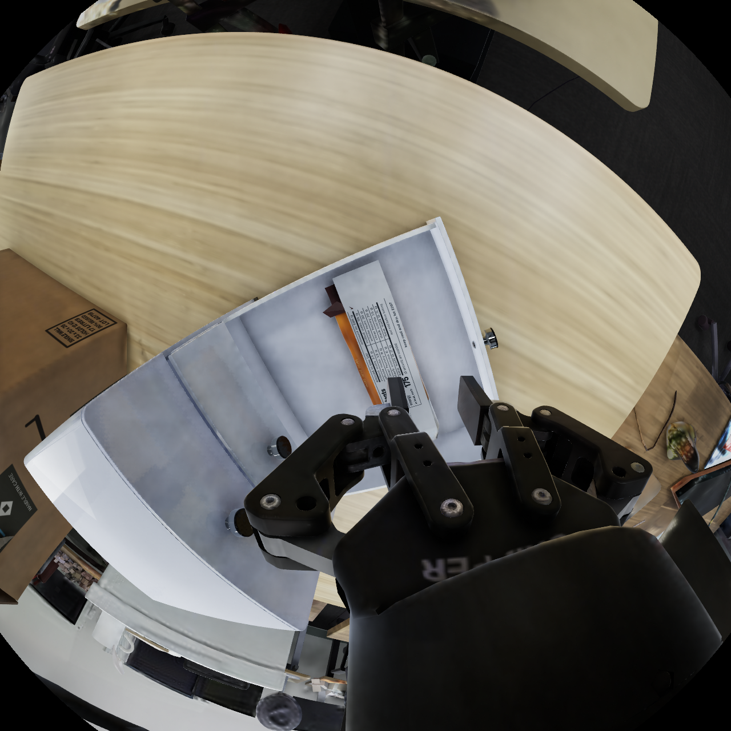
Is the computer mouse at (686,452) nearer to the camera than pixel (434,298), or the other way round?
Pixel (434,298)
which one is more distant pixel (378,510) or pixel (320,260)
Pixel (320,260)
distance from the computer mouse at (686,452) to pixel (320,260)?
56.4cm
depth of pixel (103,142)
16.7cm
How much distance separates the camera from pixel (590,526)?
6.1cm
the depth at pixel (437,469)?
8.2cm
